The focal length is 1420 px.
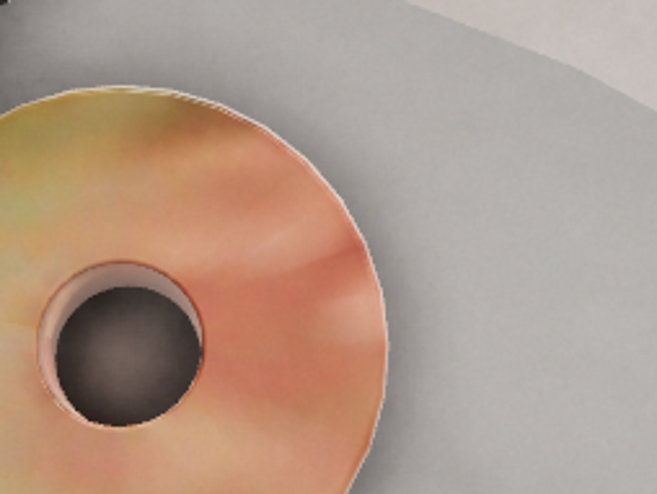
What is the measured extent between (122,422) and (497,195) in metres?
0.041

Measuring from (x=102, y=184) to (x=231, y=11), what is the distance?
0.028 metres

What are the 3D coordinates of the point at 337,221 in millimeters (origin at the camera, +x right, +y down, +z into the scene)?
(1, -2, 120)

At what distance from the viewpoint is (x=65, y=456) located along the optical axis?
0.375 ft

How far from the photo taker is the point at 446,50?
139mm

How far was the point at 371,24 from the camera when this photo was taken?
139mm

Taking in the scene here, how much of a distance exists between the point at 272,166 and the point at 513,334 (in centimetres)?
3.0

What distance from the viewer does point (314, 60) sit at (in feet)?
0.451

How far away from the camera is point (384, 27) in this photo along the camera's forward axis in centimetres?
13.9

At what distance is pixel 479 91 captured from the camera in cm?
13.8

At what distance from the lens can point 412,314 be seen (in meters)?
0.134

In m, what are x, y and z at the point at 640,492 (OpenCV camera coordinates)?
(0.029, 0.023, 0.133)

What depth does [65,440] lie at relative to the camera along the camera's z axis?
115 mm
